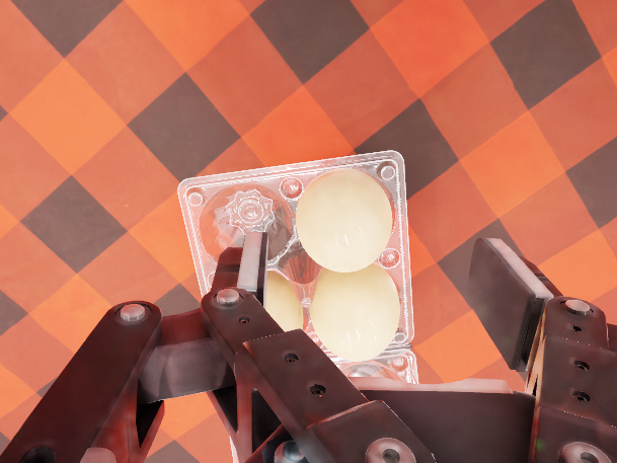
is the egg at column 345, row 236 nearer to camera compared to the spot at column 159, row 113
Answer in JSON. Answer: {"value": true}
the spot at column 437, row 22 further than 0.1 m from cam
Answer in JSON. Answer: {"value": true}
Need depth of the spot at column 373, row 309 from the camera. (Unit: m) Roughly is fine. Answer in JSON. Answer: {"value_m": 0.24}
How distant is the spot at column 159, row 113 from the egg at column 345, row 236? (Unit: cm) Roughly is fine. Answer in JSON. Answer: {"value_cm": 12}
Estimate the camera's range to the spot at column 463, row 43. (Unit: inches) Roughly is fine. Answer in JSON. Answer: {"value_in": 10}
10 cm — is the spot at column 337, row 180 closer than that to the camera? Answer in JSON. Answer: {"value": false}
